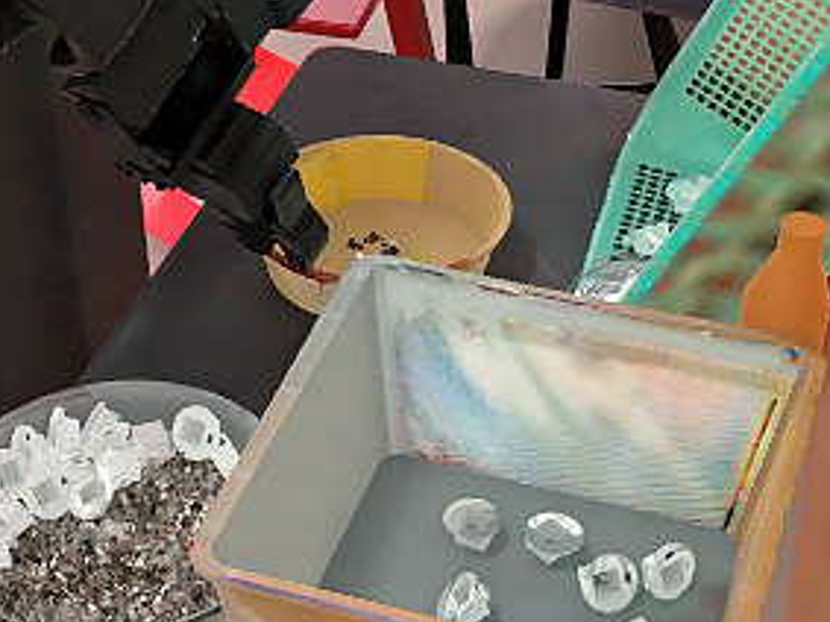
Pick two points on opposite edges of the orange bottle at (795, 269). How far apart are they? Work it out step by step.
True size ≈ 7.3 cm
Endpoints: (778, 334), (810, 214)
Size in pixels = sqrt((810 - 778)^2 + (334 - 214)^2) = 124 px
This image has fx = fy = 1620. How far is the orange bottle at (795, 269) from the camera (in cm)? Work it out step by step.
Depth = focal length * true size / size in pixels = 1620 * 7.3 / 124 = 95.4 cm
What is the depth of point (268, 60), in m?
2.154
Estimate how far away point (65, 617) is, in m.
1.000
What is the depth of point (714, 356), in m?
0.989
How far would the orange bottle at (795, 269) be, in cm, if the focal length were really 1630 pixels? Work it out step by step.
Depth = focal length * true size / size in pixels = 1630 * 7.3 / 124 = 96.0 cm
